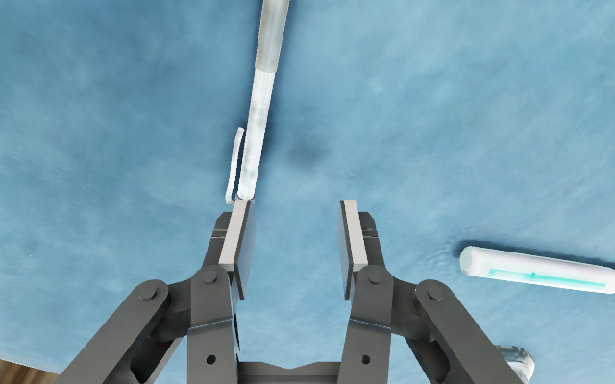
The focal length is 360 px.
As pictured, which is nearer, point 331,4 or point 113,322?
point 113,322

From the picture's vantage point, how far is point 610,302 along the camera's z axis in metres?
0.27

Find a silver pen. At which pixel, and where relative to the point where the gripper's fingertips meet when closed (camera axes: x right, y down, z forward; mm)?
(260, 99), offset (-15, -54, 1)

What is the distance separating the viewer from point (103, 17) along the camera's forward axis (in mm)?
144

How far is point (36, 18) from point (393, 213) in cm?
19.1

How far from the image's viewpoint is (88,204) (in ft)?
0.67

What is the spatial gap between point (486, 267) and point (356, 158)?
10.8cm

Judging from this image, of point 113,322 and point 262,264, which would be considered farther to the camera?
point 262,264

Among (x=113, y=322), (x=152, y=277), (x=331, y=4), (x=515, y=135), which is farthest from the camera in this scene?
(x=152, y=277)

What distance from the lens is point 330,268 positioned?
240 millimetres

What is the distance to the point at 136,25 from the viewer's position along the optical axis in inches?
5.73

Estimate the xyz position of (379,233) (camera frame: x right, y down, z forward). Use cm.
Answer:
(4.4, 2.6, 22.1)

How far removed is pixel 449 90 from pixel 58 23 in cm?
16.8

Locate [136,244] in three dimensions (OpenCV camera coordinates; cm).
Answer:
(-10.6, 3.3, 22.3)

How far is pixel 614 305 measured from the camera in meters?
0.27

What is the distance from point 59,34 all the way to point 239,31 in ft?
0.24

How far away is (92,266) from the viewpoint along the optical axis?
23.5cm

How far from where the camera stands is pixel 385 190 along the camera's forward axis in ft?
0.66
